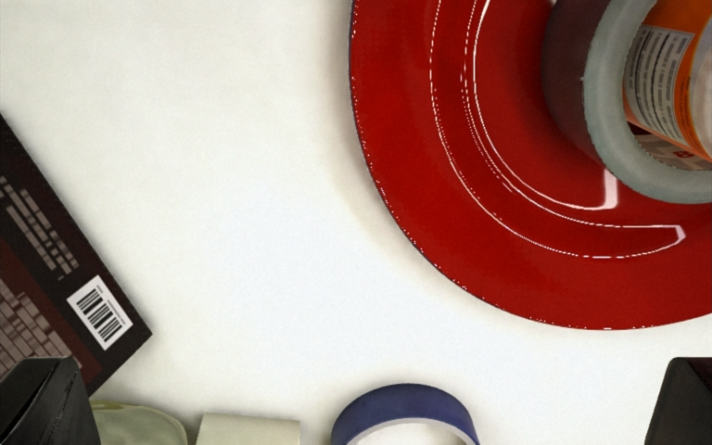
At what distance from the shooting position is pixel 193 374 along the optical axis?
0.969 feet

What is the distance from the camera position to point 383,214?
0.260 m

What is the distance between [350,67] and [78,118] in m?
0.123

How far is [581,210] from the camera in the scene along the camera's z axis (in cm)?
26.2

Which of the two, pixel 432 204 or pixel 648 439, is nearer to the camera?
pixel 648 439

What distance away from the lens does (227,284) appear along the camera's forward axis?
0.273 m

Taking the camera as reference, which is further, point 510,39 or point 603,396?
point 603,396

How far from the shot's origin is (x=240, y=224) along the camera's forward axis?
0.850 ft

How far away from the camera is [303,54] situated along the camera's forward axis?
0.227 metres

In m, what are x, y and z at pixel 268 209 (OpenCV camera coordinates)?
(-0.042, -0.006, 0.256)

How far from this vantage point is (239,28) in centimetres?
22.2

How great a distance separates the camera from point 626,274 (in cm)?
26.1

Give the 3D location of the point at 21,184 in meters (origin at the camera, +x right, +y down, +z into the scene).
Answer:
(-0.146, -0.016, 0.234)

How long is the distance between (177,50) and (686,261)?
0.254m

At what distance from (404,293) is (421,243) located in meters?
0.047

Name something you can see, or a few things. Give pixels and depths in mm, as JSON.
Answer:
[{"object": "blue tape roll", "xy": [460, 422], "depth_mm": 291}]

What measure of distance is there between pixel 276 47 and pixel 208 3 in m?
0.032

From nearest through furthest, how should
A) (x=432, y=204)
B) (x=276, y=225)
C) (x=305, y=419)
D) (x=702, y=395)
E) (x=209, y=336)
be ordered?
(x=702, y=395), (x=432, y=204), (x=276, y=225), (x=209, y=336), (x=305, y=419)
